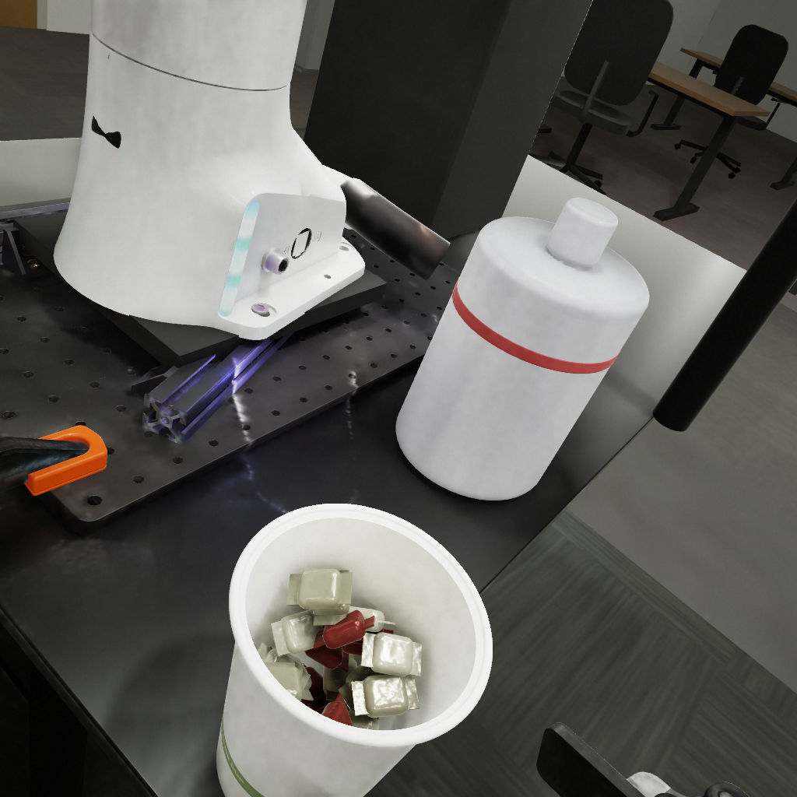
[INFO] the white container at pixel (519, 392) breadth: 10 cm
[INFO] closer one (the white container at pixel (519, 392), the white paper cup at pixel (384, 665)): The white paper cup
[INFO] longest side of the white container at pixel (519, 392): 19 cm
